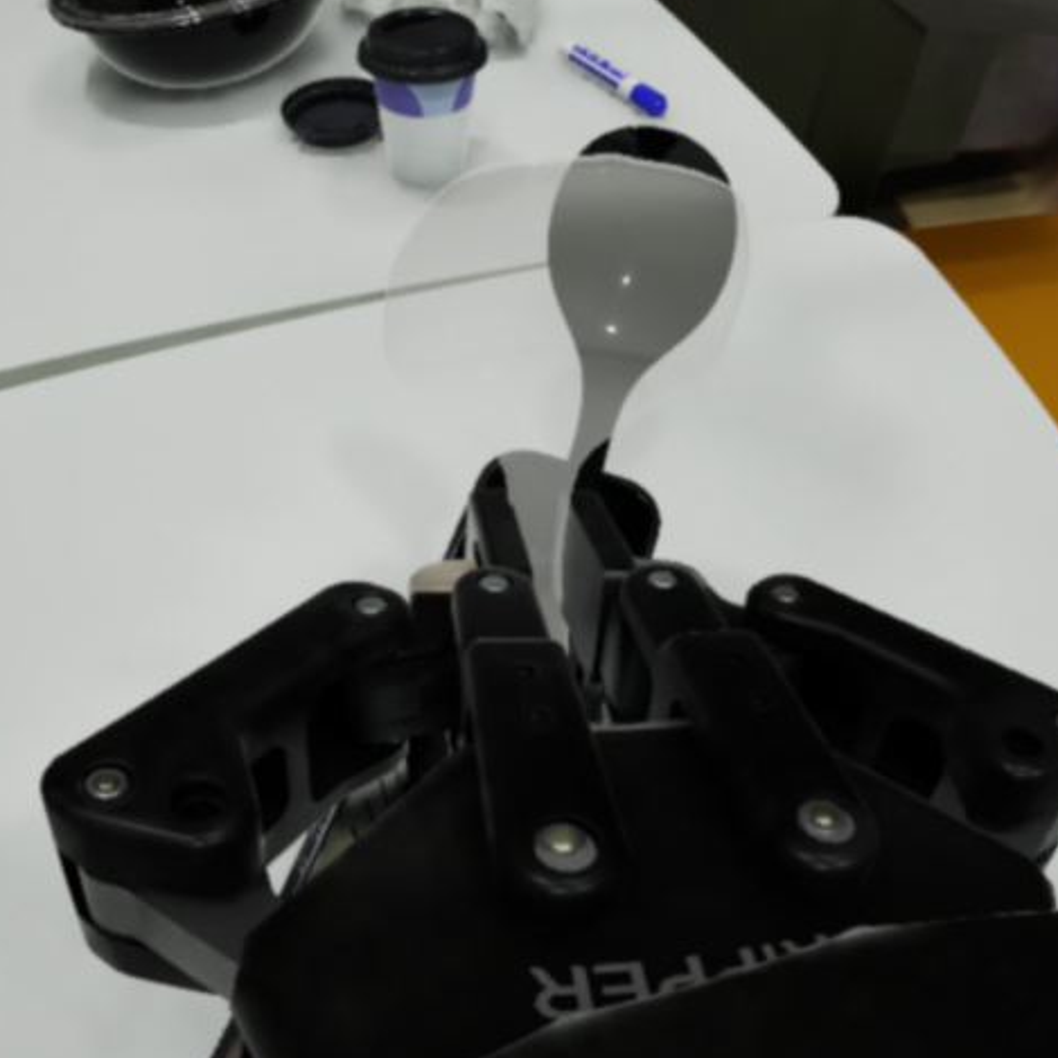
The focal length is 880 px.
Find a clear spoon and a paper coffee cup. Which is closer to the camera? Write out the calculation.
Clear spoon: pixel (580, 344), depth ≈ 15.2 cm
Paper coffee cup: pixel (436, 159), depth ≈ 55.0 cm
Depths: 15.2 < 55.0
Closer: clear spoon
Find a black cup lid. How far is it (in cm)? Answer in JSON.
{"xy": [334, 122], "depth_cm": 62.7}
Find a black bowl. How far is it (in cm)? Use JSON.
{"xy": [249, 50], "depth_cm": 62.7}
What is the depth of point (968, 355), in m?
0.464
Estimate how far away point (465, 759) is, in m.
0.093
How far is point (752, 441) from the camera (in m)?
0.434
